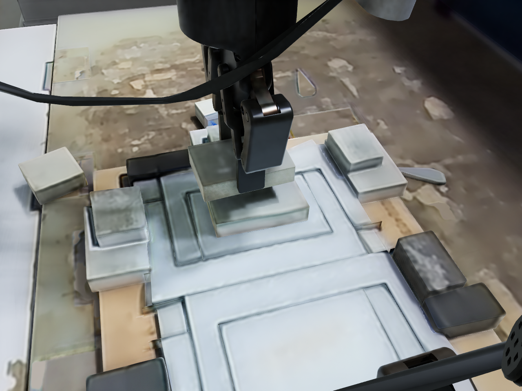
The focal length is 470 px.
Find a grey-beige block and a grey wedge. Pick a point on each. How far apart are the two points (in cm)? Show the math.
Grey-beige block: at (49, 173), depth ≈ 46.5 cm
Grey wedge: at (432, 173), depth ≈ 49.8 cm
Gap in the image plane ≈ 39.3 cm
Depth gap = 49.8 - 46.5 = 3.3 cm
Total distance = √(gap in the image plane² + depth gap²) = √(39.3² + 3.3²) = 39.4 cm
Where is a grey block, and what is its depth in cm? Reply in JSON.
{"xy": [222, 159], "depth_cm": 37.8}
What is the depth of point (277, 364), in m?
0.32
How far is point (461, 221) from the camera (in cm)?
45.7
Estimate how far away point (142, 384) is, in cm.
29.9
